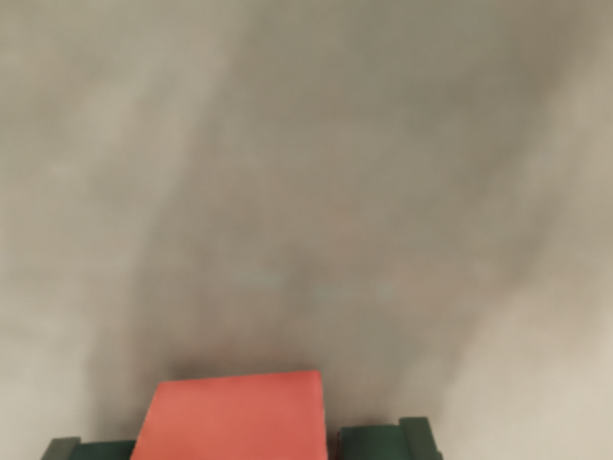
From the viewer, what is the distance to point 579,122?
0.17 meters

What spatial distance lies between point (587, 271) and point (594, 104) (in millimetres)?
31

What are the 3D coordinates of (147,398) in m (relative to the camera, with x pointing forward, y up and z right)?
(0.183, -0.032, -0.031)

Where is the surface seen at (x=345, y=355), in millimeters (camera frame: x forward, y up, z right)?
(182, -24, 7)

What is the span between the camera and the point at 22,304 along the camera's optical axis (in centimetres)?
17.9

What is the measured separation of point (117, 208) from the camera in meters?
0.18

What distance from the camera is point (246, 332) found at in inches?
7.11

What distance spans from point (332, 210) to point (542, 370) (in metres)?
0.05

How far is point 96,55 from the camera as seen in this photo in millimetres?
170

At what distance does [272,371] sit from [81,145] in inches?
2.19

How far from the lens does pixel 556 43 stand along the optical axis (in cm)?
17.0

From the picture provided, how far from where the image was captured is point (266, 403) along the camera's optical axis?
6.55 inches

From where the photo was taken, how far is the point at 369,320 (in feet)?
0.59

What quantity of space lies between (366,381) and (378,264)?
2.3 cm

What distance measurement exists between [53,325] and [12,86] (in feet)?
0.15

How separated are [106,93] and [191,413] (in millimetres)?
59

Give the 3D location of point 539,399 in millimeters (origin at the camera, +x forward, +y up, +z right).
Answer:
(184, -33, 45)

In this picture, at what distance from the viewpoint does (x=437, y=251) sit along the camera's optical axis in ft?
0.58
